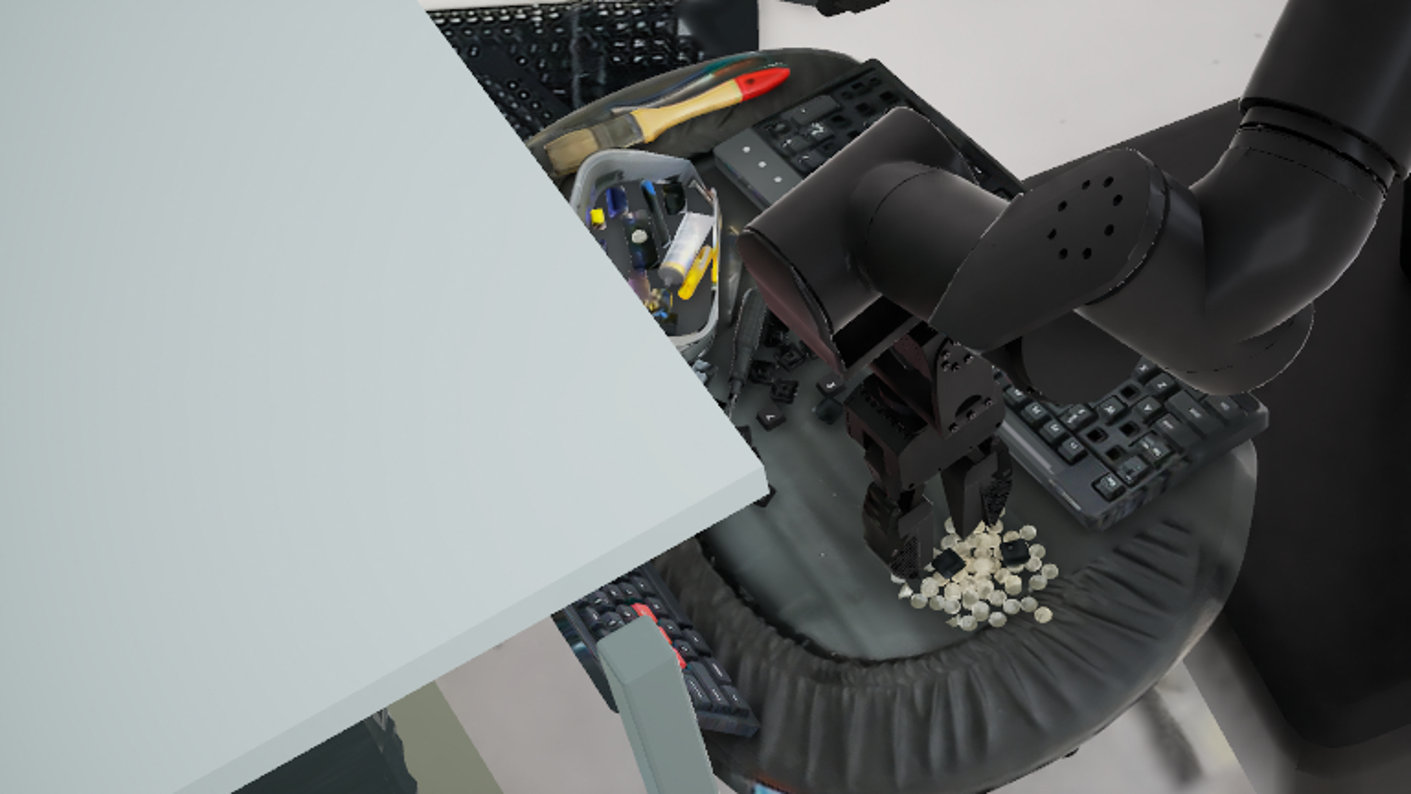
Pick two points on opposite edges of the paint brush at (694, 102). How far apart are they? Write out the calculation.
Physical size ≈ 19.0 cm
Edge pixels: (549, 161), (788, 64)
Size in the image = √((788 − 549)² + (161 − 64)²) = 258 px
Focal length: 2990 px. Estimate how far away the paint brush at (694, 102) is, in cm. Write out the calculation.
Depth = focal length × physical size / size in the image = 2990 × 19.0 / 258 = 220.2 cm
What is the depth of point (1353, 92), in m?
1.348
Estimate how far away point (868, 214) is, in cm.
156.8
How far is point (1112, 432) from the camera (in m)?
1.954
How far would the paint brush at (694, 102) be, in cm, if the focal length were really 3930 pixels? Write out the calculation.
Depth = focal length × physical size / size in the image = 3930 × 19.0 / 258 = 289.4 cm
